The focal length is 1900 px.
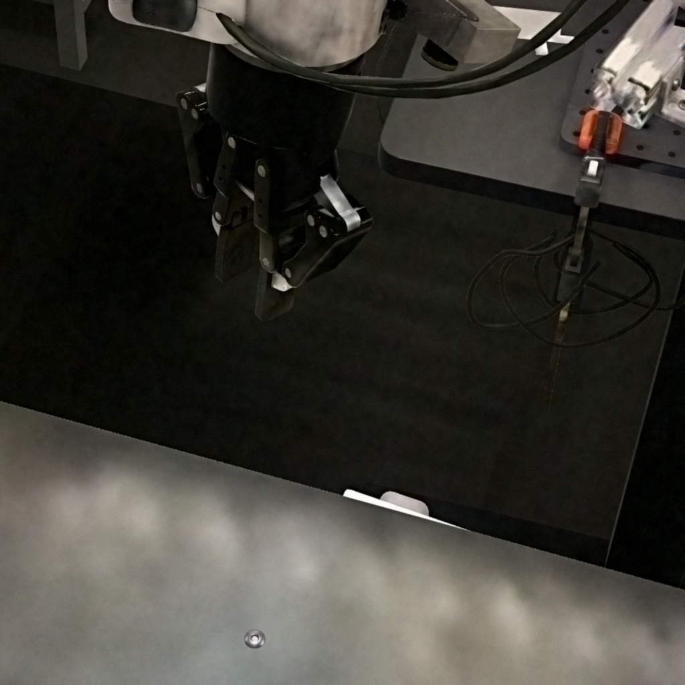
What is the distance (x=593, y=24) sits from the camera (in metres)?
0.867

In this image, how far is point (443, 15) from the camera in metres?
0.926

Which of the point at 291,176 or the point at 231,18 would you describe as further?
the point at 291,176

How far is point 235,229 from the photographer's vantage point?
1.019 meters

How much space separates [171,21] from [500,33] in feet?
0.538

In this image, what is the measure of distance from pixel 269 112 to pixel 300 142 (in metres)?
0.024

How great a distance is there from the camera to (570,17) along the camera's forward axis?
0.837 meters

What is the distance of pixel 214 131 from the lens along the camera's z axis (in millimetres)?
1020

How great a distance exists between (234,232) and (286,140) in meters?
0.111

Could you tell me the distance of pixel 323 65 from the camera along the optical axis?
2.909 ft

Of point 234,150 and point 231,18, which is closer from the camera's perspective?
point 231,18

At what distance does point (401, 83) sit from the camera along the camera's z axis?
2.808 ft

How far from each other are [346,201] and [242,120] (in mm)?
68

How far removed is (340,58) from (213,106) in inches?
3.08

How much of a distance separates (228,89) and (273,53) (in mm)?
55

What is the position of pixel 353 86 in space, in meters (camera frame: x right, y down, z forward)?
(0.005, -0.117, 0.867)

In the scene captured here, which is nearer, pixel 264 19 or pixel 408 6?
pixel 264 19

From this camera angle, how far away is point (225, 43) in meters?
0.885

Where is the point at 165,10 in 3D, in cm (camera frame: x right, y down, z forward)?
(-8.2, -15.4, 88.3)

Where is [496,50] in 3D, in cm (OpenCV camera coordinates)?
(7.6, -14.5, 94.2)

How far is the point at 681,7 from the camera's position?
153.2 centimetres
